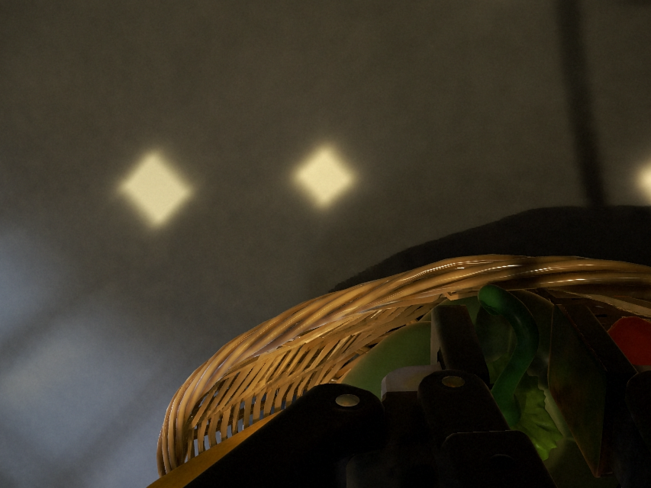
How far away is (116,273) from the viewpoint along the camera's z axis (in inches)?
12.32

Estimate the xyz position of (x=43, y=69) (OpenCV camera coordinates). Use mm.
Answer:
(-106, -66, 278)

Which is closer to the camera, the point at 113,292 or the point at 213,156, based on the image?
the point at 213,156

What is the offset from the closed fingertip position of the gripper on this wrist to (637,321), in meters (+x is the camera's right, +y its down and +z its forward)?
(0.040, -0.002, 0.023)

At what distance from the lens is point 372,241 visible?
0.250 meters

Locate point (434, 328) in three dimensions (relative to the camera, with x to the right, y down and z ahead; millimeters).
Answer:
(24, 18, 158)

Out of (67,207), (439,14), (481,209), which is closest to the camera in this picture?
(439,14)

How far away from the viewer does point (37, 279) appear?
33.8 cm

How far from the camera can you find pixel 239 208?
0.268m

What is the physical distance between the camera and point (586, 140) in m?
0.204

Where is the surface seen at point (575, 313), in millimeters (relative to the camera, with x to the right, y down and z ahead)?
(54, 15, 157)

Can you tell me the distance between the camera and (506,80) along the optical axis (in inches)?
8.11

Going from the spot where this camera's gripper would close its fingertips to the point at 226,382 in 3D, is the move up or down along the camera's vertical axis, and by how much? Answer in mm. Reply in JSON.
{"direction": "down", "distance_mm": 22}

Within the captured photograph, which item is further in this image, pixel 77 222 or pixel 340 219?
pixel 77 222

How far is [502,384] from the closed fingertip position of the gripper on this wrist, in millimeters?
11

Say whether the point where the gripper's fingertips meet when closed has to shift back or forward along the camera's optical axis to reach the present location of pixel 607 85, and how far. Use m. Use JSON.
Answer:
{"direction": "forward", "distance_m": 0.027}

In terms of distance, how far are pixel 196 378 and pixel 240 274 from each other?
65 mm

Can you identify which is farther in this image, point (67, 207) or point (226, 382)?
point (67, 207)

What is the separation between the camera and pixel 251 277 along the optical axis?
28.1 cm

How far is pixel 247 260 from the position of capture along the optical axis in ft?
0.912

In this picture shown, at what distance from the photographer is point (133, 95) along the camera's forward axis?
265 millimetres

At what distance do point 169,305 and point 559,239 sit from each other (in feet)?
0.537

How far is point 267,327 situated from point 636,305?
94 mm

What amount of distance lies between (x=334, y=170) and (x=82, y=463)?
0.807ft

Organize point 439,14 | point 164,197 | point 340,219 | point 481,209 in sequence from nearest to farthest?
point 439,14 < point 481,209 < point 340,219 < point 164,197

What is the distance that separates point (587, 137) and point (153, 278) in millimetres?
182

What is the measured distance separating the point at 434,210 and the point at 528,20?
6.5 centimetres
